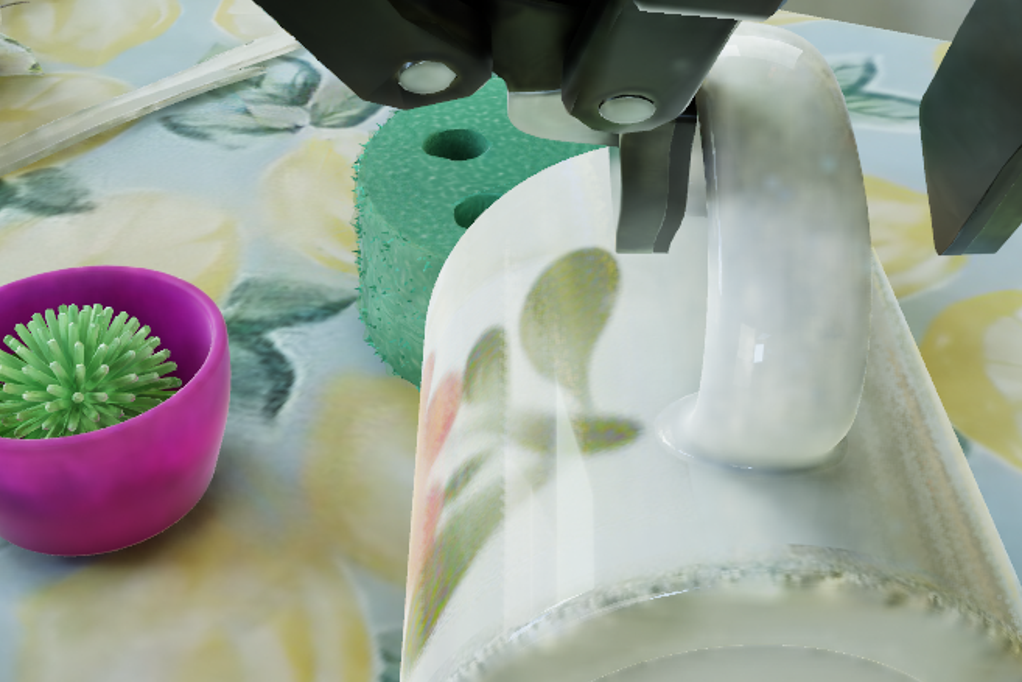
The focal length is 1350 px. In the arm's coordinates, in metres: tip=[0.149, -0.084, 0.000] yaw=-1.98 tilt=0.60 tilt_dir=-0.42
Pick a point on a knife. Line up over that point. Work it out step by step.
Knife: pixel (91, 116)
Where the gripper would land: (776, 315)
Gap right in the picture ~ -0.162 m
Gap up in the picture ~ 0.215 m
Picture right, in the arm's axes = (cos(yaw), sin(yaw)) = (cos(-1.98), sin(-1.98)) = (-0.398, -0.917)
Picture up, in the arm's axes = (-sin(yaw), cos(yaw)) = (0.917, -0.398)
Move = gap right * picture right + gap up * picture up = -0.162 * (-0.398, -0.917) + 0.215 * (0.917, -0.398) = (0.262, 0.063) m
Goal = tip + move = (0.149, -0.084) + (0.262, 0.063) = (0.411, -0.021) m
Distance to move = sqrt(0.262**2 + 0.063**2) = 0.269 m
Lined up before the move (within 0.02 m)? 0.269 >= 0.02, so no
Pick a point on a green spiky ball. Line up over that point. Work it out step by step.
Green spiky ball: pixel (105, 380)
Where the gripper would land: (776, 315)
Gap right in the picture ~ -0.113 m
Gap up in the picture ~ 0.055 m (as if seen from straight overhead; perspective puts the point's pixel below the landing spot)
Picture right, in the arm's axes = (cos(yaw), sin(yaw)) = (cos(-1.98), sin(-1.98)) = (-0.398, -0.917)
Picture up, in the arm's axes = (-sin(yaw), cos(yaw)) = (0.917, -0.398)
Move = gap right * picture right + gap up * picture up = -0.113 * (-0.398, -0.917) + 0.055 * (0.917, -0.398) = (0.095, 0.082) m
Goal = tip + move = (0.149, -0.084) + (0.095, 0.082) = (0.244, -0.002) m
Distance to move = sqrt(0.095**2 + 0.082**2) = 0.125 m
Lined up before the move (within 0.02 m)? 0.125 >= 0.02, so no
